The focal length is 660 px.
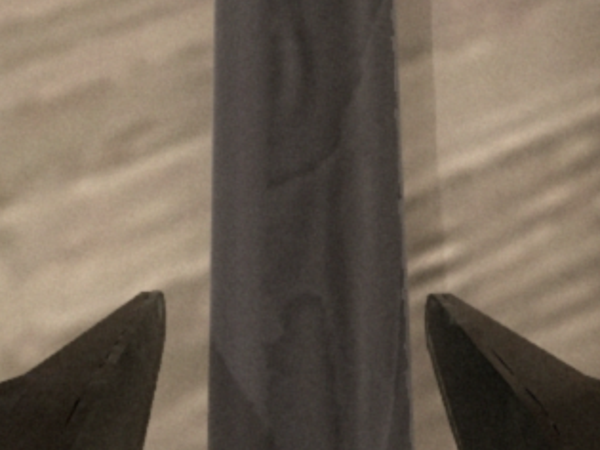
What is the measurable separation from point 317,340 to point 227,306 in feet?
0.041

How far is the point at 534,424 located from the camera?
5.3 cm

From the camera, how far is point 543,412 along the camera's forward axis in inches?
2.10

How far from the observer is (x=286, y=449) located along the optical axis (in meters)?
0.076

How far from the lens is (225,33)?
0.089 meters

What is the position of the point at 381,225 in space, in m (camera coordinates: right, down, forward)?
(0.010, 0.000, 0.083)

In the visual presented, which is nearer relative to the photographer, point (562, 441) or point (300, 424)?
point (562, 441)

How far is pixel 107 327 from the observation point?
7.1 cm

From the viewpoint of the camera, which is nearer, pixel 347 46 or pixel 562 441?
pixel 562 441

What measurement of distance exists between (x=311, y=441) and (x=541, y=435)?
31 millimetres

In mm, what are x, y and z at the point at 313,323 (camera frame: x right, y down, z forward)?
(2, 11, 77)

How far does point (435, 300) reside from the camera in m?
0.084

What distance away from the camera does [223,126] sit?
3.42 inches

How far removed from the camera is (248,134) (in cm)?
8.3

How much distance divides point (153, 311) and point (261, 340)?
0.014 meters

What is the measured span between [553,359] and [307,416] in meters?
0.028
